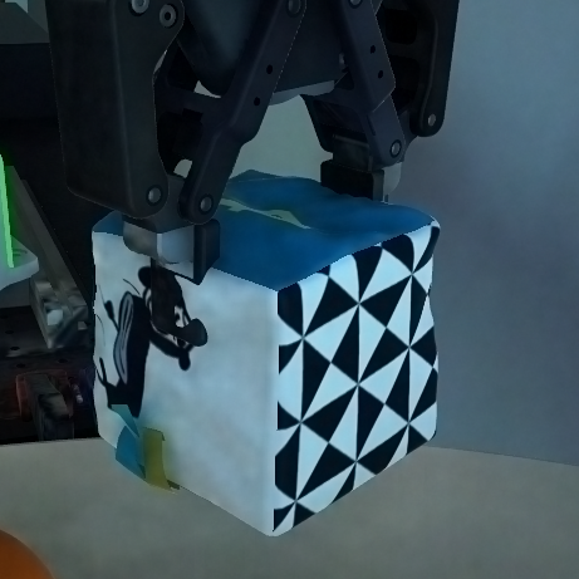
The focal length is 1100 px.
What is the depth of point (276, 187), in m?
0.357
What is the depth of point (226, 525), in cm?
41.3
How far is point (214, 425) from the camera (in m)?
0.316
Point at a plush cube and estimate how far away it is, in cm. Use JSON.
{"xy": [346, 279], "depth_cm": 30.5}
